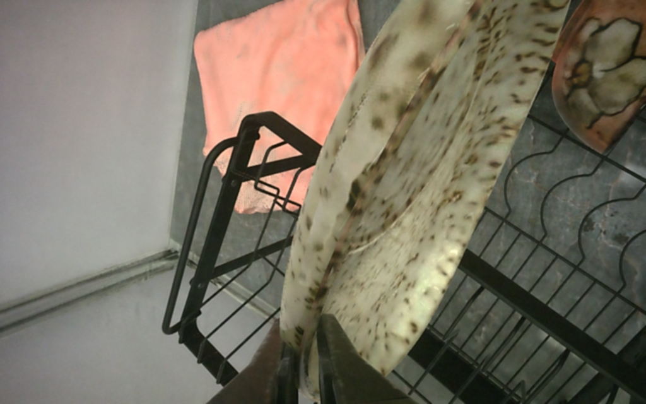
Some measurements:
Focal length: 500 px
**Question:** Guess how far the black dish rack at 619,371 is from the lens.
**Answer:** 21.3 cm

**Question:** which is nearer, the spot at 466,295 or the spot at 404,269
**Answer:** The spot at 404,269

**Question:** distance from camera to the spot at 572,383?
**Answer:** 47.3 cm

